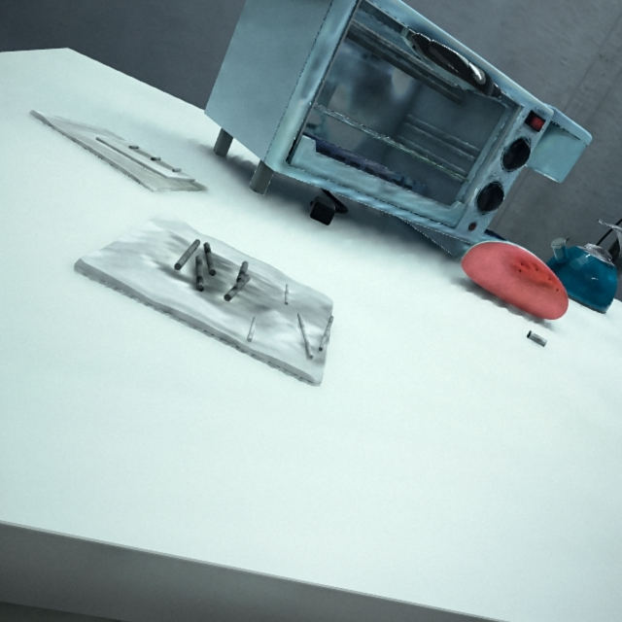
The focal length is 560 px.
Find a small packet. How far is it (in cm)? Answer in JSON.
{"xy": [148, 172], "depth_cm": 42.4}
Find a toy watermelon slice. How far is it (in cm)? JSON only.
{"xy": [538, 288], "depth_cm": 59.2}
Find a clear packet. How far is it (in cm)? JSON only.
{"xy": [235, 312], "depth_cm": 27.0}
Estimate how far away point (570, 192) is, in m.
1.653
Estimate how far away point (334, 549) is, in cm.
16.3
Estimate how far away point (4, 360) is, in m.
0.172
